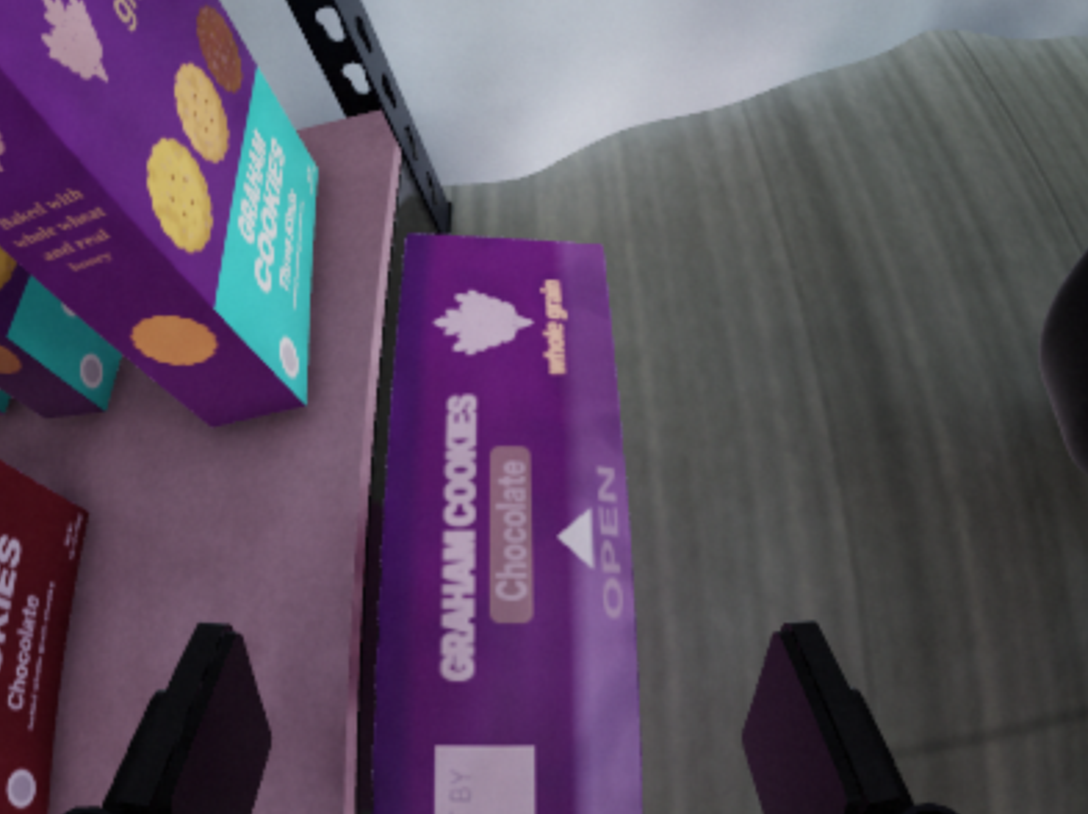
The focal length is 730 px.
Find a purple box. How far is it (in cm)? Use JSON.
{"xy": [496, 624], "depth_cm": 12.1}
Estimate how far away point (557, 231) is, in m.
0.40
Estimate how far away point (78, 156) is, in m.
0.16
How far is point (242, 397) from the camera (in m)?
0.27
